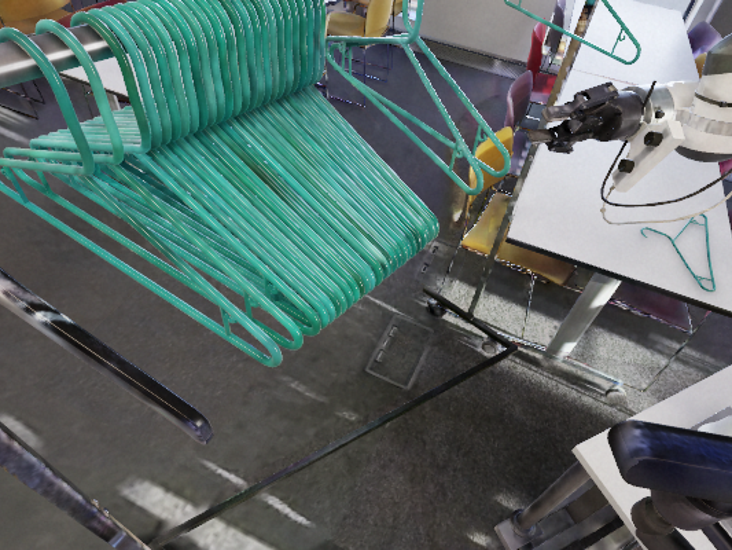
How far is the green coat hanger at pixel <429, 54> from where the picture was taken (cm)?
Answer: ~63.4 cm.
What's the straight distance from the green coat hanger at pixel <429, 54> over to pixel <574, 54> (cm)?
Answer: ~75.7 cm.
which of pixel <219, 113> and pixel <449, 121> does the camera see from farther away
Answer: Pixel <449, 121>.
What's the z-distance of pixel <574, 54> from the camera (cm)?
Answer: ~118.0 cm.
